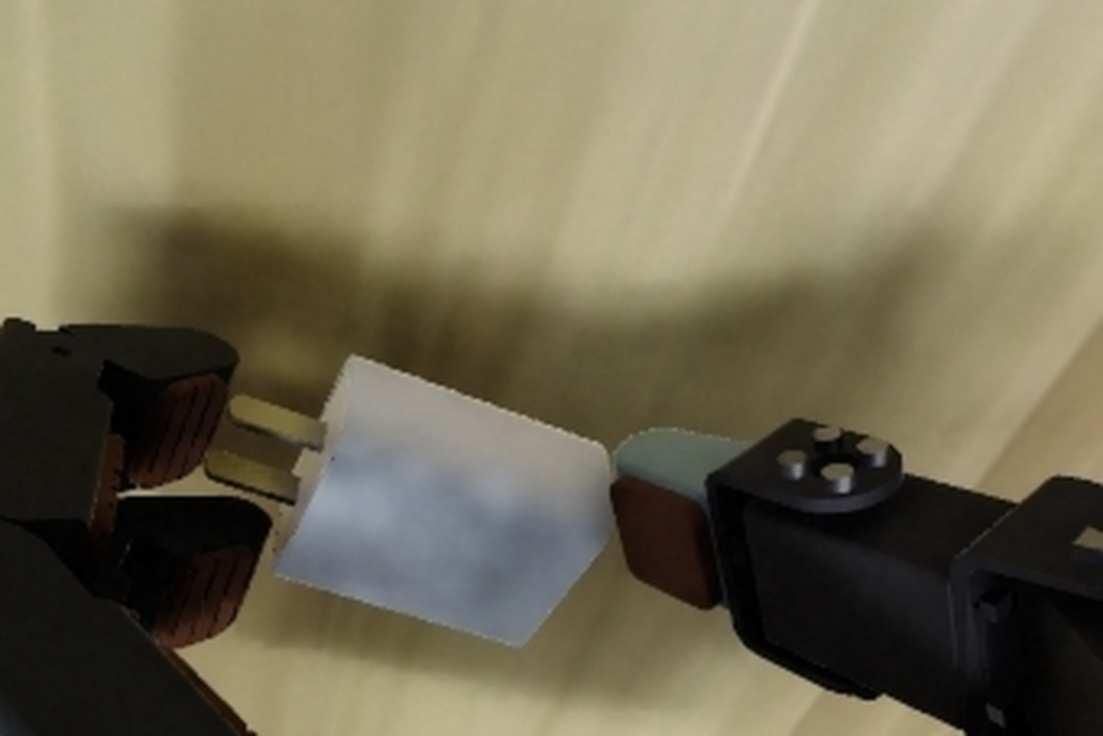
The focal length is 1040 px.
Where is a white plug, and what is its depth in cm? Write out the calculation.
Location: (397, 507)
Edges: (369, 602), (445, 389)
Apparent span = √((445 − 369)² + (602 − 389)²) = 226 px
True span ≈ 3.7 cm
Distance from the camera = focal length × true span / apparent span = 1040 × 3.7 / 226 = 17.0 cm
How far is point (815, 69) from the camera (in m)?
0.157
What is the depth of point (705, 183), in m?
0.169
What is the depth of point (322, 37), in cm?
15.1
